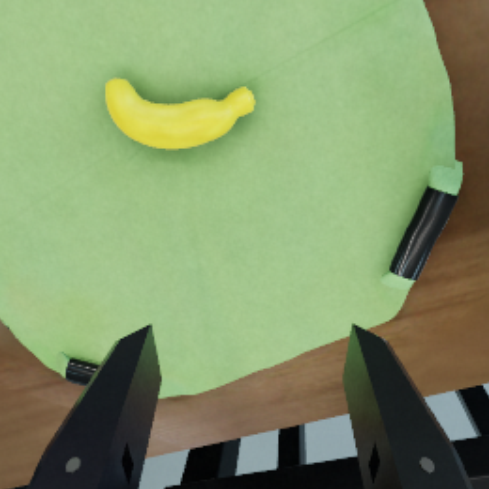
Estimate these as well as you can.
fingertip plane to the yellow banana at (136, 115): 10.1 centimetres.
fingertip plane to the point at (205, 409): 8.4 centimetres.
wrist frame vert delta from the gripper's centerline to the yellow banana at (136, 115): Up 4.0 centimetres.
left/right shift for the yellow banana at (136, 115): Left 5.5 centimetres.
left-right and up-down from the tool axis to the point at (205, 409): Left 3.3 centimetres; down 16.3 centimetres.
